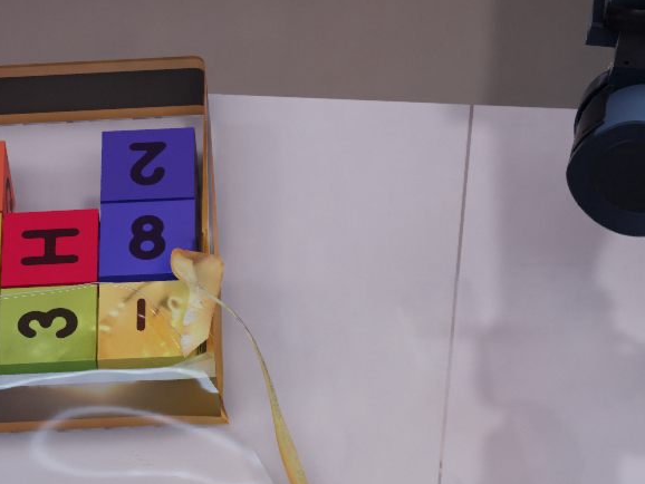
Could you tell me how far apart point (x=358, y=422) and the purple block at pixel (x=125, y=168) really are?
~0.18 m
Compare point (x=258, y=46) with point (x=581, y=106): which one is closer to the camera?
It looks like point (x=581, y=106) is nearer.
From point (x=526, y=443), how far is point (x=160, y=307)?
Roughly 0.20 m.
